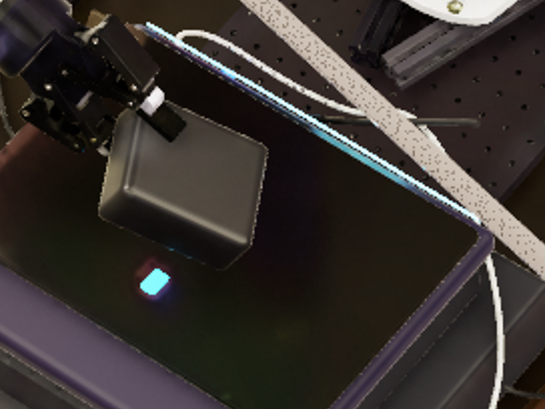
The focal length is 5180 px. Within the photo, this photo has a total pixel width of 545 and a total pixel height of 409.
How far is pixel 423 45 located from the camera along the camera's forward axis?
4337 millimetres

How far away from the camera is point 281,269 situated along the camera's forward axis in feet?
13.290

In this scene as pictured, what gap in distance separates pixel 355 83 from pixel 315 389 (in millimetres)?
1945

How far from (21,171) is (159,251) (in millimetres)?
142

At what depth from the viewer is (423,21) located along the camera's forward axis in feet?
14.351

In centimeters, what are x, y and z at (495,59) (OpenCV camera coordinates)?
(18.8, -12.2, 434.6)

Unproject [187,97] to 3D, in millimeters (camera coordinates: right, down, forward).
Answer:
(-68, -86, 4156)

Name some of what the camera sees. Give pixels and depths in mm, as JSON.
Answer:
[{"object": "rounded rectangular box", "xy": [147, 181], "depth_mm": 3954}]

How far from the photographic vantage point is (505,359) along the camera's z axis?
413.5 cm

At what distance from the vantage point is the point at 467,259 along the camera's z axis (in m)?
4.048

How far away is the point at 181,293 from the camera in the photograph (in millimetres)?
4051

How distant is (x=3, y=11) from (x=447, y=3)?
51.2 cm

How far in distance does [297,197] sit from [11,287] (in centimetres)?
23.7

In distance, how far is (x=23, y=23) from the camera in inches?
155.93

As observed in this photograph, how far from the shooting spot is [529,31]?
4353mm
